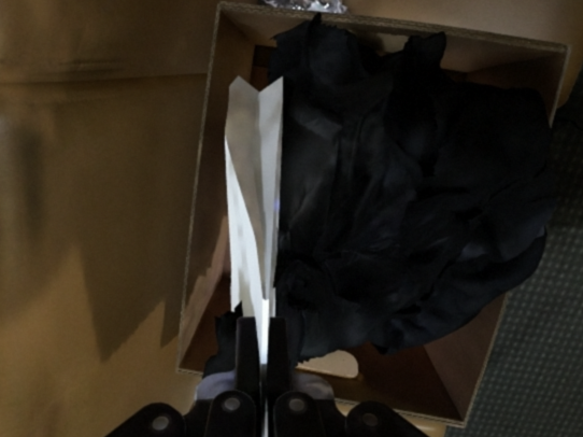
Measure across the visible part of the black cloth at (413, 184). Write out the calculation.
Actual span ~ 30.4 cm
Endpoints: (409, 37), (418, 346)
Span in pixels = sqrt((418 - 409)**2 + (346 - 37)**2) = 309 px
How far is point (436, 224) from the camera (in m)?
0.34
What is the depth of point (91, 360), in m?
0.41
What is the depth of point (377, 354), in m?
0.58
